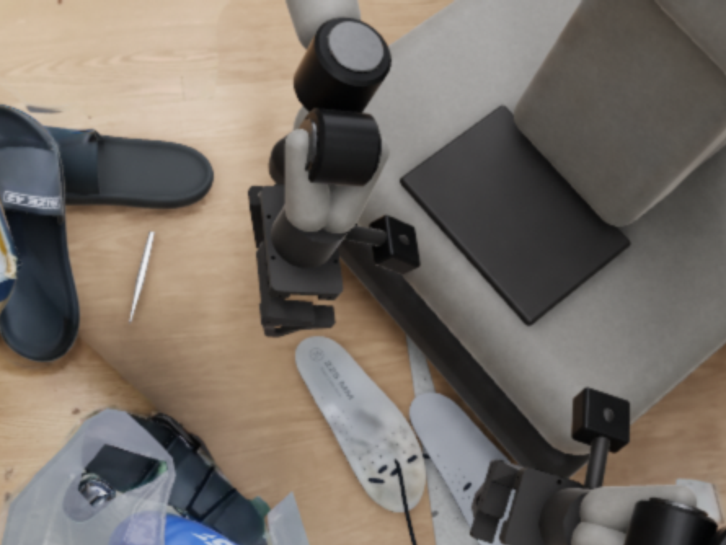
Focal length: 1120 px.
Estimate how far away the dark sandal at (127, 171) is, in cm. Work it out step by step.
Physical size: about 8.3 cm
Endpoints: (126, 206), (129, 138)
Size in the image = sqrt((129 - 126)^2 + (206 - 138)^2) = 68 px
Distance from the camera = focal length * physical size / size in the image = 1120 * 8.3 / 68 = 136.7 cm
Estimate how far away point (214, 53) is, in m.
1.38
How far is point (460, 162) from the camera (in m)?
1.15
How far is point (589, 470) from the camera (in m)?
0.89
